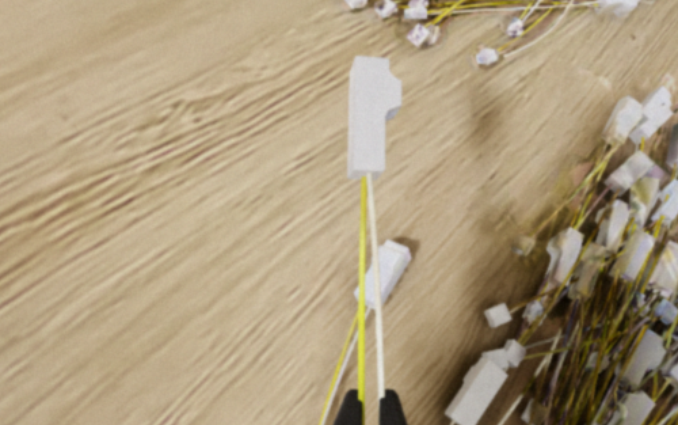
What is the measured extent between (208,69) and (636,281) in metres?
0.205

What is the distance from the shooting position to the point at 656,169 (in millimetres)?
283

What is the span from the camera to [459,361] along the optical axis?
225 millimetres

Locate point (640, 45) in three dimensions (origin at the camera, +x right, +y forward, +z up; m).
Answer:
(0.173, 0.306, 0.095)

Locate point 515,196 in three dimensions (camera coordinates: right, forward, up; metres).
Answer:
(0.082, 0.255, 0.008)

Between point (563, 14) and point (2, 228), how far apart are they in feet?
0.875

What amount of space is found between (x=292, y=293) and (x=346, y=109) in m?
0.082

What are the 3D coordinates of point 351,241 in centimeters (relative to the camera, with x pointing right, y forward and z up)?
(0.6, 22.8, -1.1)

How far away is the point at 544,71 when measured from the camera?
0.922ft

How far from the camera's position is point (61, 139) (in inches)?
8.28

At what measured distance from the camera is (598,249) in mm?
244

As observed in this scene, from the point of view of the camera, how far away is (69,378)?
190 mm

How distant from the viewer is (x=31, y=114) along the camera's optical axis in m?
0.210

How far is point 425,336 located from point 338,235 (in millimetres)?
52

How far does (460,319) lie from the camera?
0.230 metres

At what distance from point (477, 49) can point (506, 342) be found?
0.460ft

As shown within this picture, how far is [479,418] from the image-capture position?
0.693ft

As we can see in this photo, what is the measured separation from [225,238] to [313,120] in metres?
0.062
